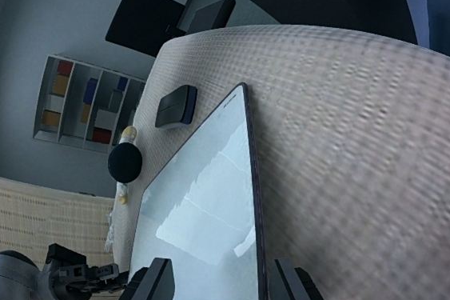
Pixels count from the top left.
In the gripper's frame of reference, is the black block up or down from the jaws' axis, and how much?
10.1 centimetres up
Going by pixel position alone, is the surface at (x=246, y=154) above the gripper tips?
yes
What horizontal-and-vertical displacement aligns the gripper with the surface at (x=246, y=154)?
1.7 centimetres right, 4.9 centimetres up
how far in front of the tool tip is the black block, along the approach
about 21.0 centimetres
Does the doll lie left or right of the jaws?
left
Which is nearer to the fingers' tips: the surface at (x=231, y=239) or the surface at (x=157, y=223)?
the surface at (x=231, y=239)
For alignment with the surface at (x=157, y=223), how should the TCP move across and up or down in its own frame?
8.1 centimetres left, 5.0 centimetres down
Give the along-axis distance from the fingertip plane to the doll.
about 31.6 centimetres
